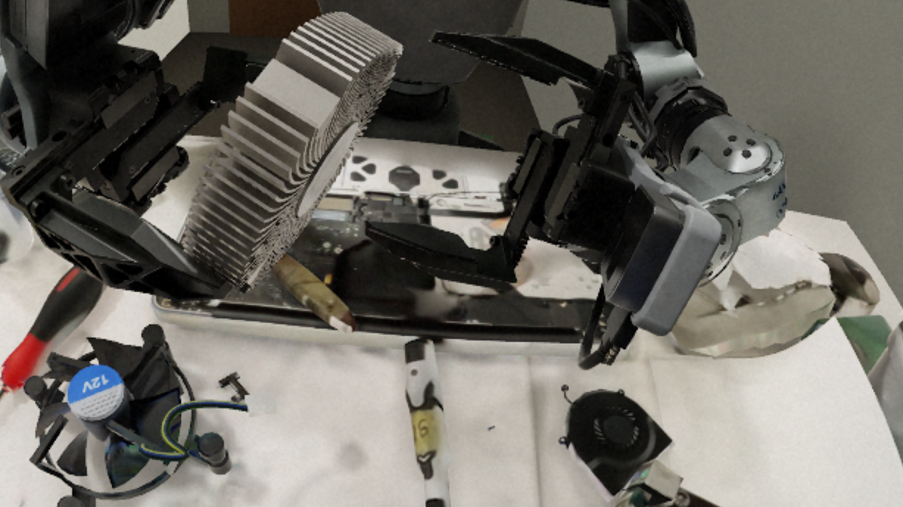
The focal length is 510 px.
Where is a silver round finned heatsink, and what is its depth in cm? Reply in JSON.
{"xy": [302, 111], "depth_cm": 11.2}
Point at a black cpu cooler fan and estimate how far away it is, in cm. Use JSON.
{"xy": [100, 397], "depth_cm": 22.2}
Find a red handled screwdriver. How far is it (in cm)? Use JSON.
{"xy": [74, 311], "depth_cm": 30.1}
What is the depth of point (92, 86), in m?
0.157
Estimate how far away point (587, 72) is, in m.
0.205
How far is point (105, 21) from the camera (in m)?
0.160
